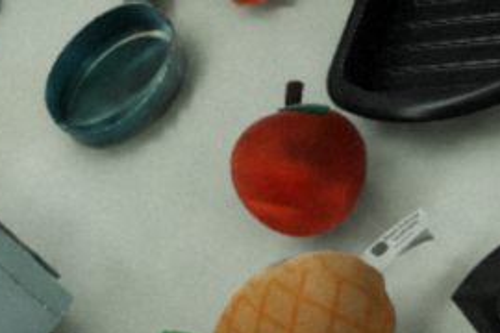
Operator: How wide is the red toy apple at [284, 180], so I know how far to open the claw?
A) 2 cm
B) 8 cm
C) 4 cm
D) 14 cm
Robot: B
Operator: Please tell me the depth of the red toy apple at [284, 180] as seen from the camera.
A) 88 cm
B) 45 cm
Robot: A
